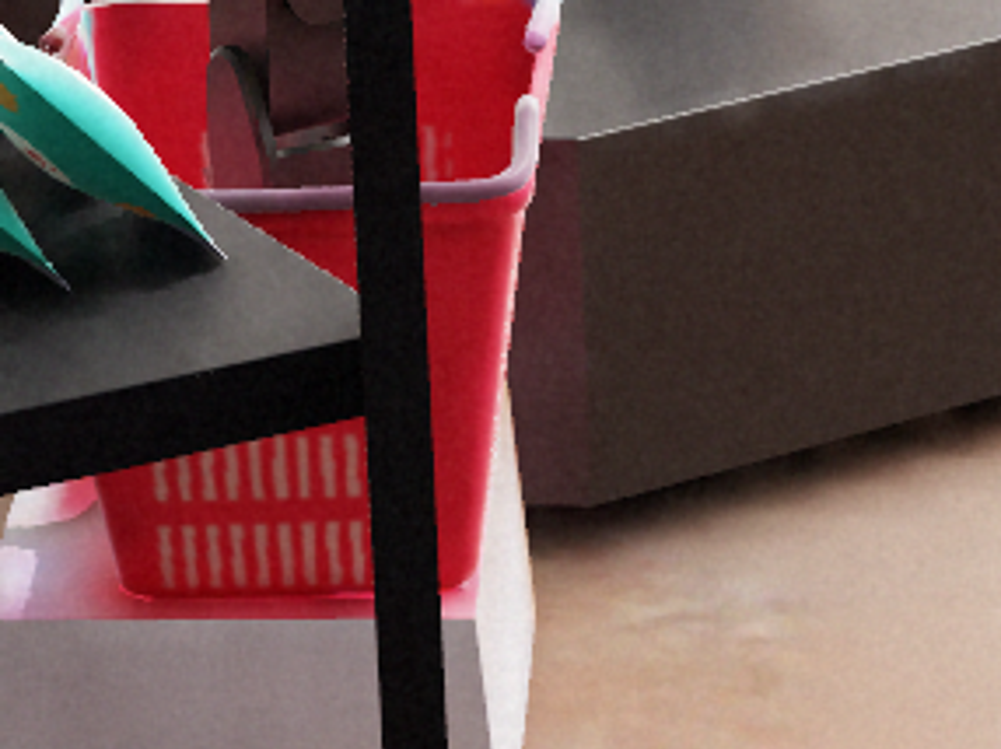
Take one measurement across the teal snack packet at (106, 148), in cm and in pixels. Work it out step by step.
True size ≈ 3.7 cm
Opposite edges: (73, 188), (129, 121)
Size in the image = √((129 − 73)² + (188 − 121)²) = 87 px
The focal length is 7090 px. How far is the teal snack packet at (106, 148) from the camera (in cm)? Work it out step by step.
Depth = focal length × true size / size in the image = 7090 × 3.7 / 87 = 301.5 cm
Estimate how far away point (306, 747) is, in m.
3.434
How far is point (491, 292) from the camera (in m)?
3.360
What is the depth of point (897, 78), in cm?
386.0
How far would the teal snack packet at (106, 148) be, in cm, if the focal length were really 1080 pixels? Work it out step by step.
Depth = focal length × true size / size in the image = 1080 × 3.7 / 87 = 45.9 cm
